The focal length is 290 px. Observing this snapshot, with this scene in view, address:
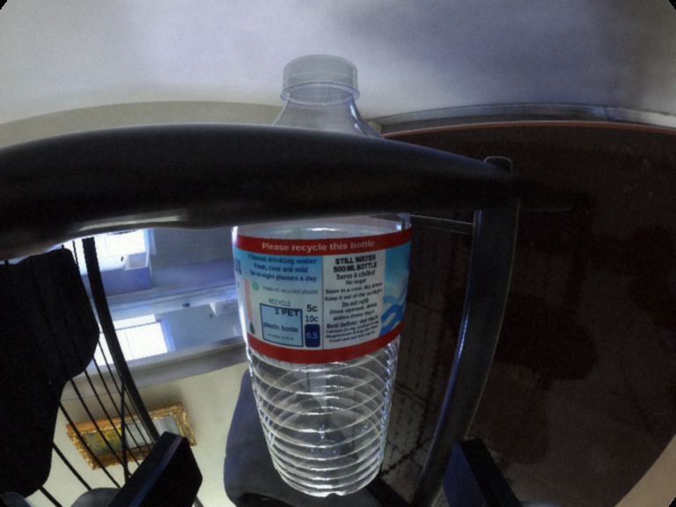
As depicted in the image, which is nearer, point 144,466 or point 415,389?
point 144,466

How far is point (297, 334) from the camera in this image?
0.269 feet

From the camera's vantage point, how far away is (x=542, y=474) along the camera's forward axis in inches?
6.70

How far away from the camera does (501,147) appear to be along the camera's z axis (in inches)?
7.68

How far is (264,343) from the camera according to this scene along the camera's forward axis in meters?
0.086

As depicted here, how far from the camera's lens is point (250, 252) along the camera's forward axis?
8.1 cm

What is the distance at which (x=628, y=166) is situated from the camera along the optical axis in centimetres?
11.4

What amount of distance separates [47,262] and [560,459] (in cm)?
43.7

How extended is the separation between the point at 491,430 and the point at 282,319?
0.277 m

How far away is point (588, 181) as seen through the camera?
0.466 ft

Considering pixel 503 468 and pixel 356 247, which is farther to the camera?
pixel 503 468

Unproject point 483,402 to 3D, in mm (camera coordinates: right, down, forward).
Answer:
(145, 149, 234)

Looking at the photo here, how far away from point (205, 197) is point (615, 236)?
8.97 inches

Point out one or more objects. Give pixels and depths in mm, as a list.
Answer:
- clear plastic bottle (322, 436): 92 mm
- black shoe rack (176, 172): 26 mm

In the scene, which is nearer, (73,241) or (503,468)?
(73,241)

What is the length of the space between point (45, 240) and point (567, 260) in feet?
0.811

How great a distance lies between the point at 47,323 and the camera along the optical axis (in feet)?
0.323

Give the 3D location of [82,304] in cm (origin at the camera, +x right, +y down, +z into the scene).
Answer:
(-21.4, 4.3, 17.0)
